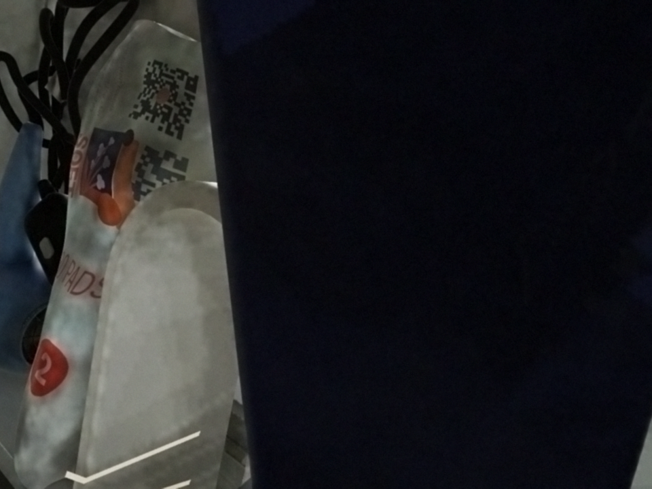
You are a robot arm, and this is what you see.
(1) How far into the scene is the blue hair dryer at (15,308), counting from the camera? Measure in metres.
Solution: around 0.367 metres
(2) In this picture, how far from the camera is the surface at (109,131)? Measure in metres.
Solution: around 0.299 metres
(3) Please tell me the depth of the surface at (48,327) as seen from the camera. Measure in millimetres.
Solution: around 285 millimetres
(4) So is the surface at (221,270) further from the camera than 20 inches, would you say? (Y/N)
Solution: N
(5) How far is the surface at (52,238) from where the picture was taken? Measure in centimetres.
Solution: around 36.7 centimetres
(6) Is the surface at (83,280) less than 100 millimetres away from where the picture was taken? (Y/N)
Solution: N
